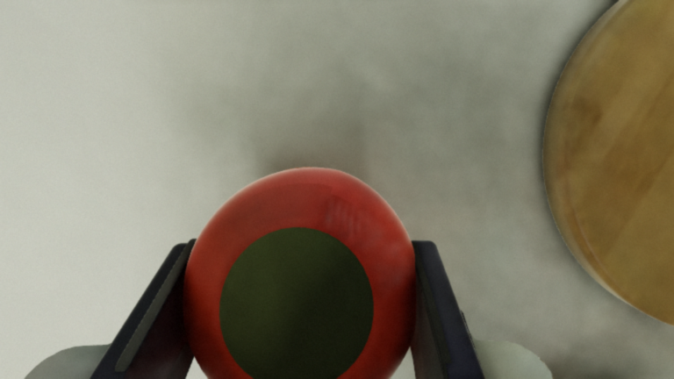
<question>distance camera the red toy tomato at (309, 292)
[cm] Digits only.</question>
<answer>7</answer>
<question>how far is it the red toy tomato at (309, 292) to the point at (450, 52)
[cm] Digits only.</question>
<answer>13</answer>
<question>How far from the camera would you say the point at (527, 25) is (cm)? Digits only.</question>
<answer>15</answer>
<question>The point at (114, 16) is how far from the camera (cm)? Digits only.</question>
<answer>15</answer>
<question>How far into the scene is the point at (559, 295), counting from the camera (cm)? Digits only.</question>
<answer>16</answer>
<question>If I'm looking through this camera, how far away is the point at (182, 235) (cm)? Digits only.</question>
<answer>16</answer>
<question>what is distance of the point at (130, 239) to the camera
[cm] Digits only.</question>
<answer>16</answer>
